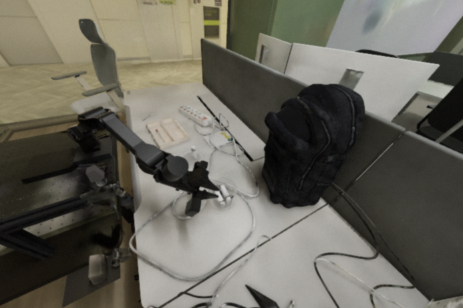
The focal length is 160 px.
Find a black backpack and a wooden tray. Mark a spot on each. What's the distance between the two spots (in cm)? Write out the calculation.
Black backpack: at (301, 121), depth ≈ 49.1 cm
Wooden tray: at (176, 133), depth ≈ 101.3 cm
Gap in the image plane ≈ 56.3 cm
Depth gap = 101.3 − 49.1 = 52.2 cm
Distance = √(gap in the image plane² + depth gap²) = √(56.3² + 52.2²) = 76.8 cm
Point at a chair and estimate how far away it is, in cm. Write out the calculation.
Location: (113, 95)
Edges: (52, 79), (117, 64)
Span in the image = √((117 − 52)² + (79 − 64)²) = 67 px
True span ≈ 72.2 cm
Depth = focal length × true span ÷ span in the image = 160 × 72.2 ÷ 67 = 172.4 cm
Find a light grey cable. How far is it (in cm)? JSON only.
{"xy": [208, 274], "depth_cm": 48.3}
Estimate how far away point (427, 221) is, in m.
0.437
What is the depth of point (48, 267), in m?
0.474
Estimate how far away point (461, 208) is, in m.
0.378
